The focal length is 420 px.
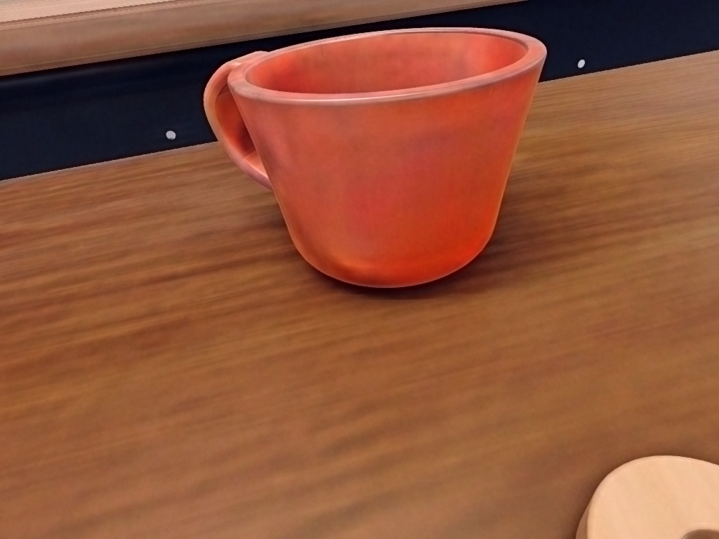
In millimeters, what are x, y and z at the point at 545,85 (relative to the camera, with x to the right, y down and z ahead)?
(89, -88, 203)

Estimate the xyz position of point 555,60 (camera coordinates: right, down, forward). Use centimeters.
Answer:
(18.3, -19.6, 39.3)

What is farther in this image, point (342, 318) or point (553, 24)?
point (553, 24)

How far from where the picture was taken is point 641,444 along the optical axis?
6.0 centimetres

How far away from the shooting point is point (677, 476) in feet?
0.155

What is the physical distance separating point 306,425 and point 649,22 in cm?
50.5

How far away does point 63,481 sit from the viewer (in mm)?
63

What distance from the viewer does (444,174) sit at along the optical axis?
6.9cm

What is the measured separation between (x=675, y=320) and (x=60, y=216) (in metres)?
0.168

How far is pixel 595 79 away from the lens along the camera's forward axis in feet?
0.667

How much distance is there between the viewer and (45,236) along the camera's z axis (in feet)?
0.417

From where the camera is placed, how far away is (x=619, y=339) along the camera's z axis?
0.075 m

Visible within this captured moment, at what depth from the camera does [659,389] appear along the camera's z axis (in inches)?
2.62

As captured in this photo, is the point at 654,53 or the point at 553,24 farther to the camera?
the point at 654,53

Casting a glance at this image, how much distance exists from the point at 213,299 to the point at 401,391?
4.9 cm

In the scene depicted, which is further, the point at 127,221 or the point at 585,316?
the point at 127,221

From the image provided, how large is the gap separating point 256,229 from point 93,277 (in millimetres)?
42
